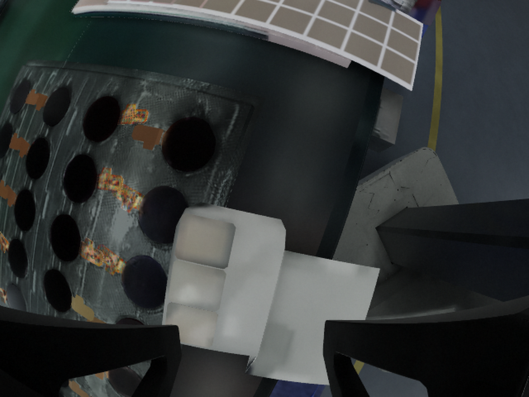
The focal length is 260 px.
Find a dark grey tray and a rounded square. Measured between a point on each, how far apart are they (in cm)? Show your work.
Dark grey tray: at (110, 304), depth ≈ 16.8 cm
Rounded square: at (199, 232), depth ≈ 14.1 cm
Offset in the image plane ≈ 11.0 cm
Depth offset = 16.8 - 14.1 = 2.7 cm
Straight-line distance = √(offset in the image plane² + depth offset²) = √(11.0² + 2.7²) = 11.3 cm
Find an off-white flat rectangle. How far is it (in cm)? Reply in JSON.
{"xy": [259, 304], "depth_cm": 14.6}
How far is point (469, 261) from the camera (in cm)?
30.2
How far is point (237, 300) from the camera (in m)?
0.145
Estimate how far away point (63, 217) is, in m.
0.174
